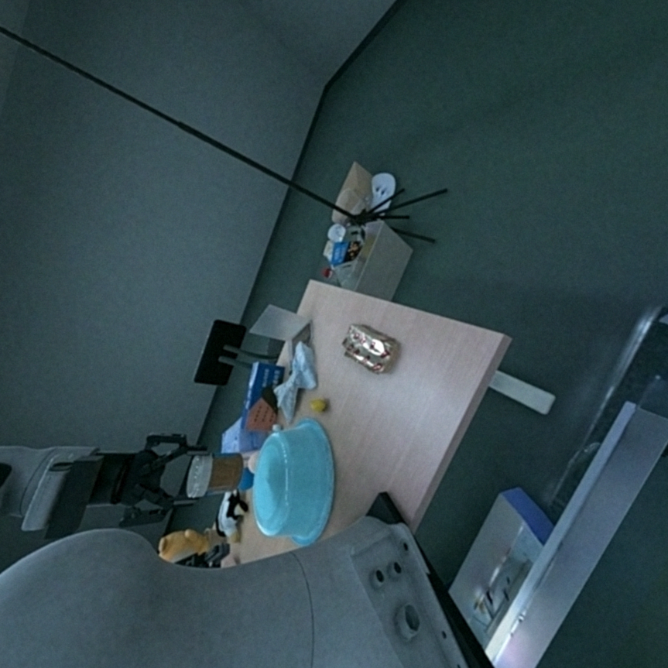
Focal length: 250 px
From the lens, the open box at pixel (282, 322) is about 77.4 centimetres away.
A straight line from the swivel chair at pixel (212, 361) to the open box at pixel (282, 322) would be 59.4 centimetres long.
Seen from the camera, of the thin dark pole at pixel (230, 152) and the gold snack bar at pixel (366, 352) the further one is the thin dark pole.
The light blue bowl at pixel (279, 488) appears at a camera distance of 50.8 centimetres.
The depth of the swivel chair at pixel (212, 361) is 119.0 centimetres.
